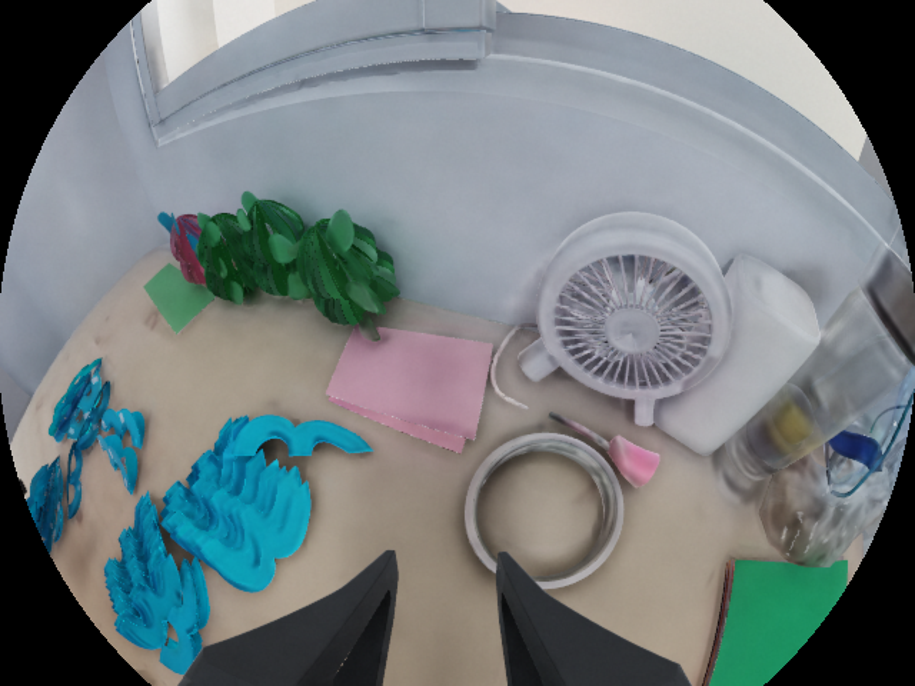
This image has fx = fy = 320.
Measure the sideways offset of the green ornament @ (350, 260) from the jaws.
Left: 2.8 inches.

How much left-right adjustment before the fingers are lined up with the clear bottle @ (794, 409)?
Right: 8.5 inches.

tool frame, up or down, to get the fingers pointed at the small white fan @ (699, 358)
Up.

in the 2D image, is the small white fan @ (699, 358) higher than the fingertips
Yes.

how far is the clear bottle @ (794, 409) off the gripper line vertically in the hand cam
Up: 1.3 inches.

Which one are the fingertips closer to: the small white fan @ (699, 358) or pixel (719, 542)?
The small white fan @ (699, 358).

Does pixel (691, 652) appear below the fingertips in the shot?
Yes.

